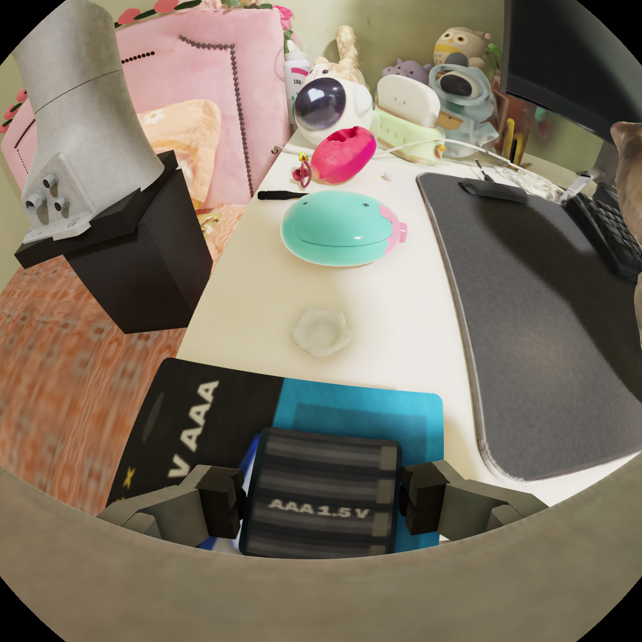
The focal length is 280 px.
Prompt: Which of the pink-red oval shell at <326, 159> or the teal egg-shaped shell at <360, 220> is the shorter distance from the camera? Answer in a sentence.
Response: Between the pink-red oval shell at <326, 159> and the teal egg-shaped shell at <360, 220>, the one closer to the camera is the teal egg-shaped shell.

Prompt: distance camera the small flower shaped dish at <334, 332>
(Unit: mm) Answer in a sentence.
Response: The photo places the small flower shaped dish at <334, 332> at a depth of 145 millimetres.

Prompt: Is the dark grey desk mat at <549, 273> more than 400 millimetres from where the picture was taken?
Response: No

Prompt: what is distance between the dark grey desk mat at <549, 273> and the teal egg-shaped shell at <360, 220>
(Unit: mm) Answer in a sentence.
Response: The distance of the dark grey desk mat at <549, 273> from the teal egg-shaped shell at <360, 220> is about 165 millimetres.

